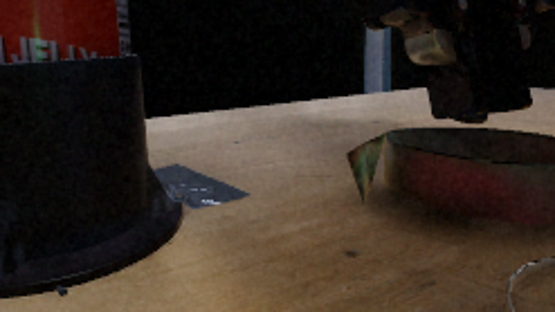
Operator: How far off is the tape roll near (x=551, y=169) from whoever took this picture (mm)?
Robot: 165
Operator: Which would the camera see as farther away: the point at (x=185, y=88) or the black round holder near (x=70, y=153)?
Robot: point at (x=185, y=88)
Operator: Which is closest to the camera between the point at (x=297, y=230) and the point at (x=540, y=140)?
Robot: point at (x=297, y=230)
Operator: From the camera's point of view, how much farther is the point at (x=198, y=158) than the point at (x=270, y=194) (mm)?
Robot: 61
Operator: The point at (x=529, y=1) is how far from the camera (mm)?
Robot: 205
